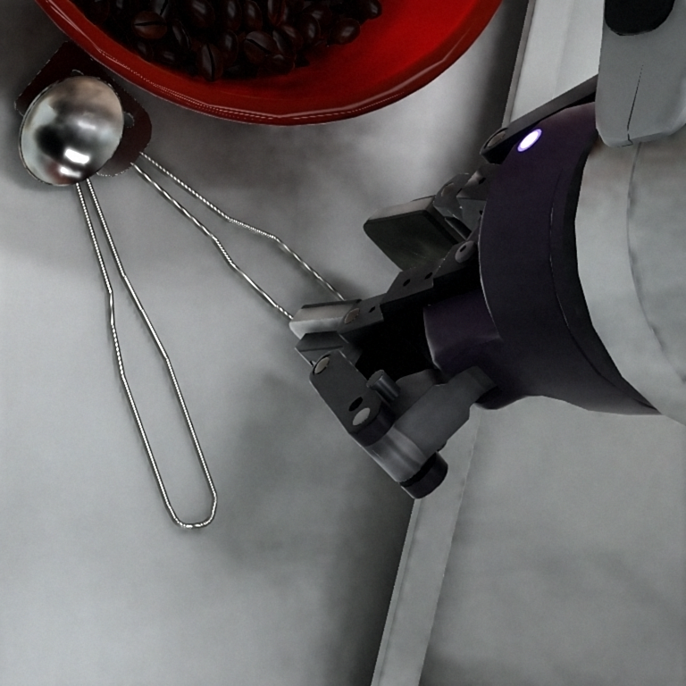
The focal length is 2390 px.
Prompt: Please determine how far apart the toy turner at (x=120, y=161) and the metal utensil at (x=54, y=132) are. (in cm) Answer in JSON.
Response: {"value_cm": 2.2}

Prompt: Is it more than 40 centimetres from the camera to the toy turner at (x=120, y=161)? Answer in JSON.
Response: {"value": true}

Prompt: Determine the distance from the spot at (x=507, y=434) to the spot at (x=6, y=74). (in cm) Answer in JSON.
Response: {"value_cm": 18.0}

Prompt: Find the distance between the metal utensil at (x=54, y=132) and the camera. (in cm) Answer in JSON.
Response: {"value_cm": 67.3}

Prompt: Estimate depth: the spot at (x=60, y=172). (in cm) Answer in JSON.
Response: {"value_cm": 67.4}

Prompt: how far between the spot at (x=454, y=543) and the spot at (x=60, y=172)
(in cm) Answer in JSON.
Response: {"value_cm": 15.6}

